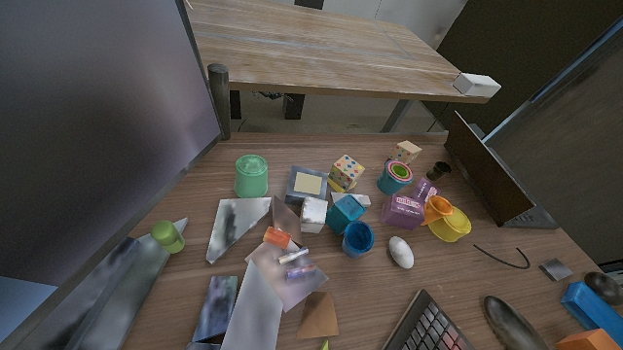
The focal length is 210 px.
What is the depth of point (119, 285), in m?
0.340
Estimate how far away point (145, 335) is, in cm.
31.9
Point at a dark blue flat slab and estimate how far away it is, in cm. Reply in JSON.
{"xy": [213, 320], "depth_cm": 32.5}
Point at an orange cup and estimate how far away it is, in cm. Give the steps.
Location: (430, 210)
Edge pixels: (429, 196), (437, 218)
Size in pixels = √((437 − 429)² + (218 − 196)²) = 23 px
Real size ≈ 5.6 cm
Depth = focal length × real size / size in pixels = 210 × 5.6 / 23 = 51.1 cm
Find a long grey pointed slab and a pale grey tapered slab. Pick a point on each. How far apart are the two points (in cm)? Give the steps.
Long grey pointed slab: at (122, 321), depth ≈ 31.5 cm
Pale grey tapered slab: at (249, 317), depth ≈ 28.1 cm
Gap in the image plane ≈ 20.2 cm
Depth gap = 31.5 − 28.1 = 3.4 cm
Distance = √(gap in the image plane² + depth gap²) = √(20.2² + 3.4²) = 20.5 cm
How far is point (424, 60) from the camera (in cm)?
89.7
